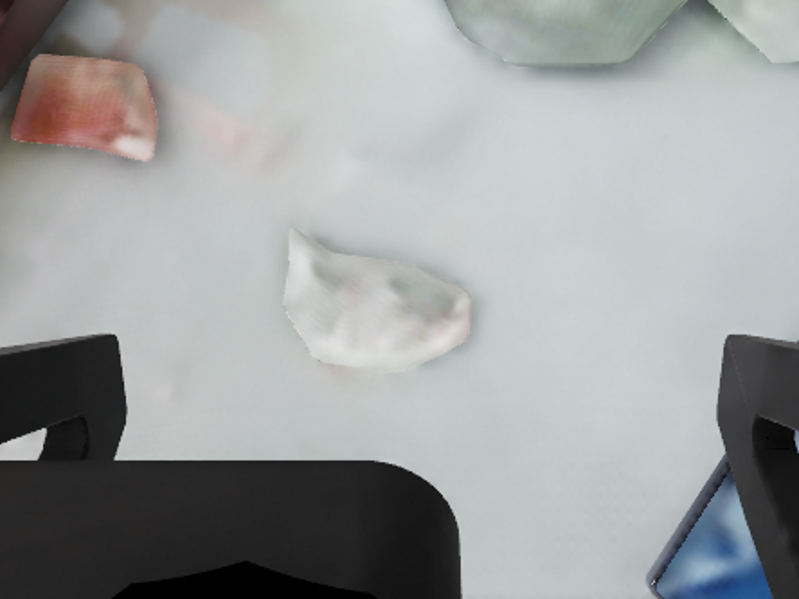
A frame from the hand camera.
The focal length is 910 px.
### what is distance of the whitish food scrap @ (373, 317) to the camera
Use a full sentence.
The z-distance from the camera to the whitish food scrap @ (373, 317) is 10.3 in.

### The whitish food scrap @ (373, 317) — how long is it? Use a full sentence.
The longest measurement of the whitish food scrap @ (373, 317) is around 2.1 in.

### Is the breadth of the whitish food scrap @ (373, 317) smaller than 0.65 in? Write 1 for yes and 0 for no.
0

